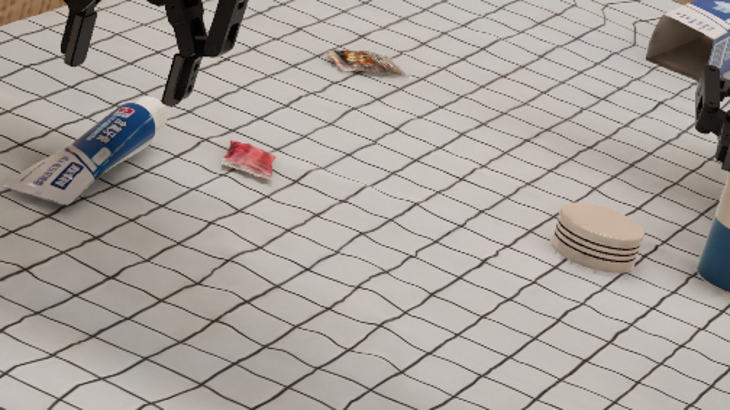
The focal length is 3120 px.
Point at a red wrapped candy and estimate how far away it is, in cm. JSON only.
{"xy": [259, 161], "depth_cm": 222.7}
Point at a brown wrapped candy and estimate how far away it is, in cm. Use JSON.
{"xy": [349, 61], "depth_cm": 251.7}
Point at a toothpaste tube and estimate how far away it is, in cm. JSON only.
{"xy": [109, 139], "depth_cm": 213.9}
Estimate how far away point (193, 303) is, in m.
1.977
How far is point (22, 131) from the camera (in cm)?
218.1
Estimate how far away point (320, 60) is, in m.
2.522
